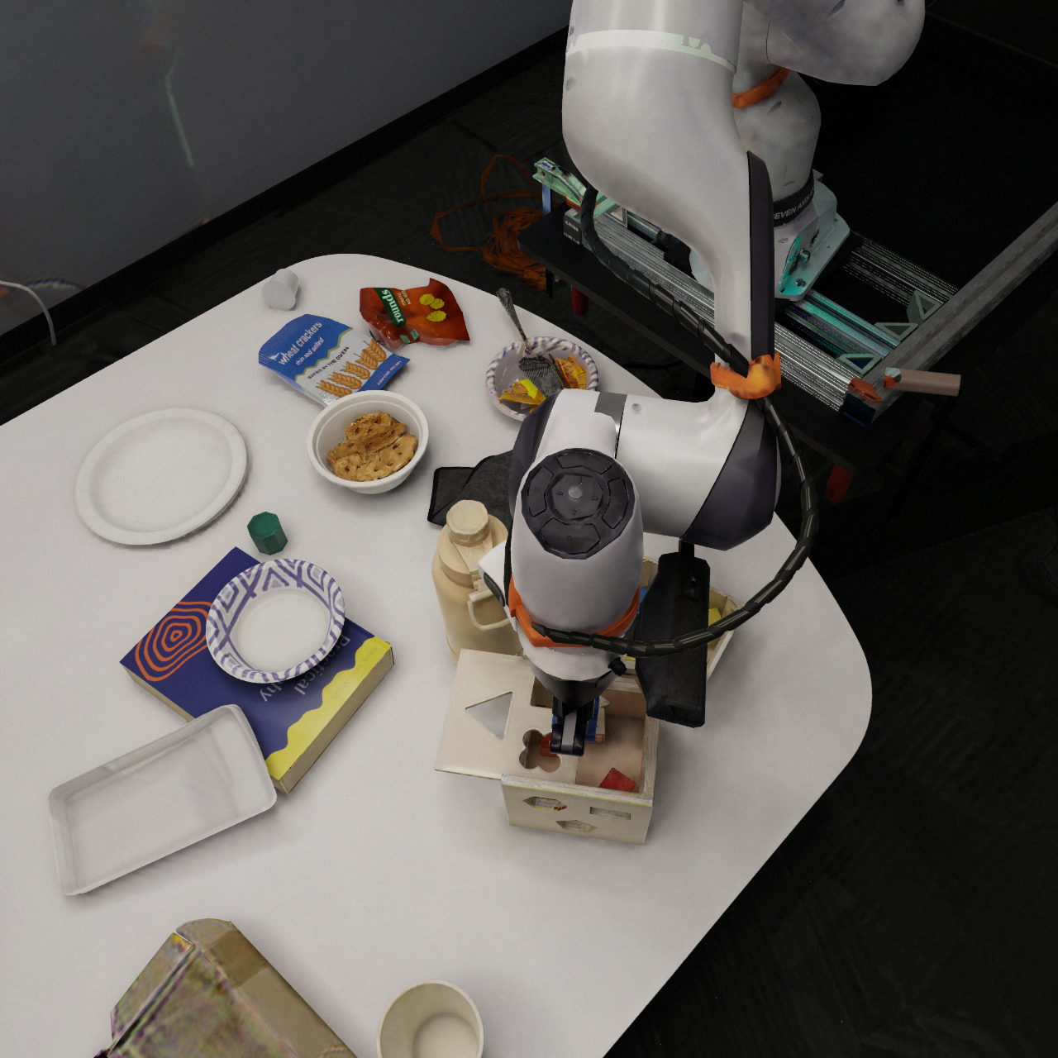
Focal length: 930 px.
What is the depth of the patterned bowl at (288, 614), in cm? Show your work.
True size ≈ 15.2 cm
Edges: (207, 643), (343, 598)
Apparent size = √((343 − 207)² + (643 − 598)²) = 143 px
Distance = focal length × true size / apparent size = 930 × 15.2 / 143 = 98.9 cm
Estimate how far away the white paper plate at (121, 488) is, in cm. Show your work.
True size ≈ 22.5 cm
Edges: (76, 504), (246, 447)
Apparent size = √((246 − 76)² + (504 − 447)²) = 179 px
Distance = focal length × true size / apparent size = 930 × 22.5 / 179 = 116.9 cm
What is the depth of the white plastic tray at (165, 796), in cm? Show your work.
True size ≈ 22.5 cm
Edges: (52, 845), (260, 750)
Apparent size = √((260 − 52)² + (845 − 750)²) = 229 px
Distance = focal length × true size / apparent size = 930 × 22.5 / 229 = 91.4 cm
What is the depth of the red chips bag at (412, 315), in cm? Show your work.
True size ≈ 14.0 cm
Edges: (367, 322), (460, 308)
Apparent size = √((460 − 367)² + (322 − 308)²) = 94 px
Distance = focal length × true size / apparent size = 930 × 14.0 / 94 = 138.5 cm
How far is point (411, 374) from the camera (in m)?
1.31
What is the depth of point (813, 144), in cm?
102.5
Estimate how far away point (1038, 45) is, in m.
1.38
